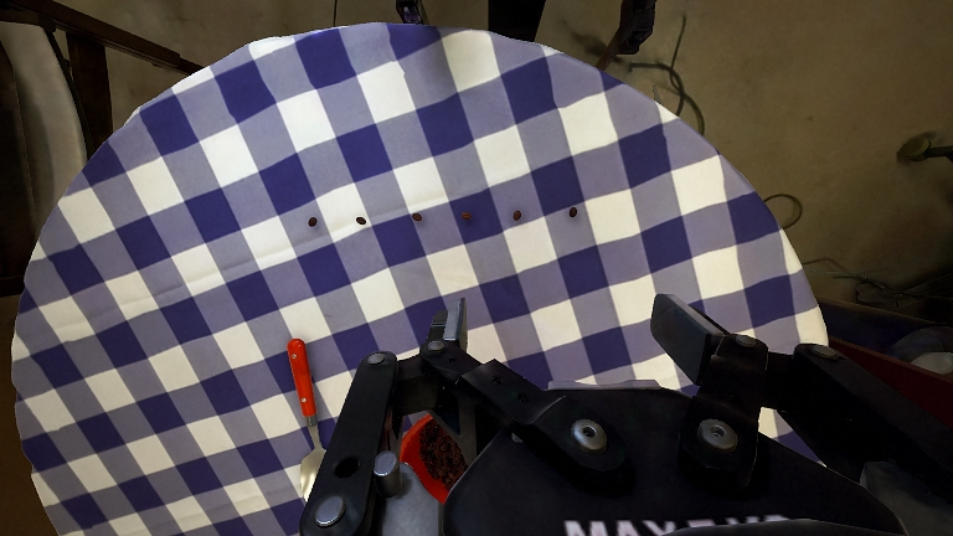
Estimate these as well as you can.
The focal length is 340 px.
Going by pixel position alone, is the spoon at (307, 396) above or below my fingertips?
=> The spoon at (307, 396) appears below the fingertips in the photo.
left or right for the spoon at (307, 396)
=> Pretty sure it's left.
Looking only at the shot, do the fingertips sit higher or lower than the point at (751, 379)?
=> In the shot, the fingertips appear higher than the point at (751, 379).
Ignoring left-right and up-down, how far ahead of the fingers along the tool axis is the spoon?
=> 12.8 centimetres ahead.
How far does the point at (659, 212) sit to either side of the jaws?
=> About 13.0 centimetres right.
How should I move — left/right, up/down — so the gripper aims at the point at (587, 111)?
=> 5.7 centimetres right and 10.0 centimetres up, roughly.
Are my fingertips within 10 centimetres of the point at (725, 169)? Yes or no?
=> no
